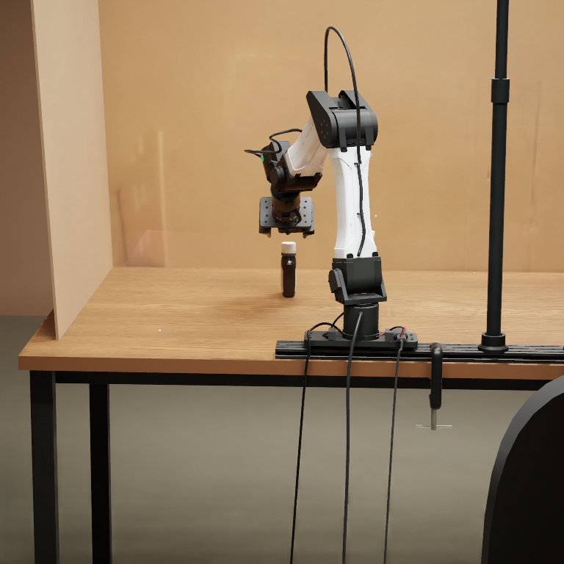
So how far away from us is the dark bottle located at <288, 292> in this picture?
11.3 feet
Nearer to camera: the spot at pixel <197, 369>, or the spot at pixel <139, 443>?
the spot at pixel <197, 369>
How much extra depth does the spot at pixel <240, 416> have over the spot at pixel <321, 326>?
6.5 feet
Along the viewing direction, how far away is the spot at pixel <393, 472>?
15.4 feet
